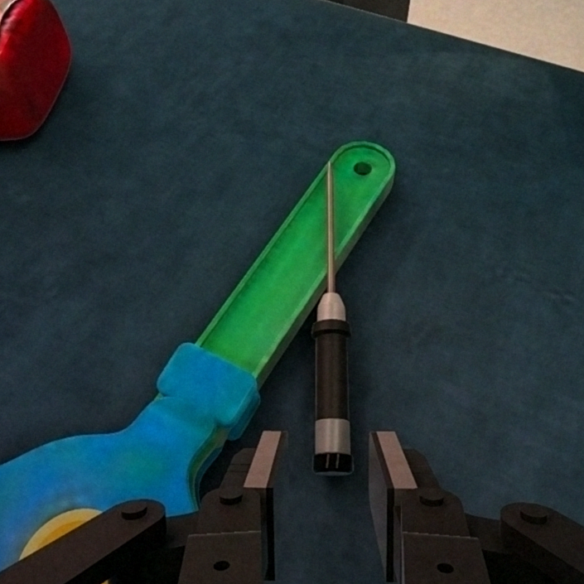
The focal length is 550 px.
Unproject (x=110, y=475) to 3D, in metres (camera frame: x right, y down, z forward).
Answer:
(-0.055, 0.056, 0.168)

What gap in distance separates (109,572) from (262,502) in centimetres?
3.5

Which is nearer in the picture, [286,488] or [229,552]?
[229,552]

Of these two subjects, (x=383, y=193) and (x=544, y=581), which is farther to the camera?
(x=383, y=193)

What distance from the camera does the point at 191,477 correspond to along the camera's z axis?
0.575 feet

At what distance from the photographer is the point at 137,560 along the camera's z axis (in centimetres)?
10.3

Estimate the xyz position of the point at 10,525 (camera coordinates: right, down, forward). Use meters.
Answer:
(-0.082, 0.068, 0.161)

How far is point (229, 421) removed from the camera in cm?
17.7

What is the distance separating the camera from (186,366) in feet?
0.615

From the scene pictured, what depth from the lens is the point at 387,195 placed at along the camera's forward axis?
9.56 inches

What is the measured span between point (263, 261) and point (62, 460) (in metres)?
0.099

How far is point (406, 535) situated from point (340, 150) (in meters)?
0.187

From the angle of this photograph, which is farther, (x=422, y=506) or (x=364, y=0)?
(x=364, y=0)

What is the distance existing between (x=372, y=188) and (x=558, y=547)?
0.550 feet

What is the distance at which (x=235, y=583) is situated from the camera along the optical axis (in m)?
0.078

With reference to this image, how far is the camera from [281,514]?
0.445ft

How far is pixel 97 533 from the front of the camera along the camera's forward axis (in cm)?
10.1
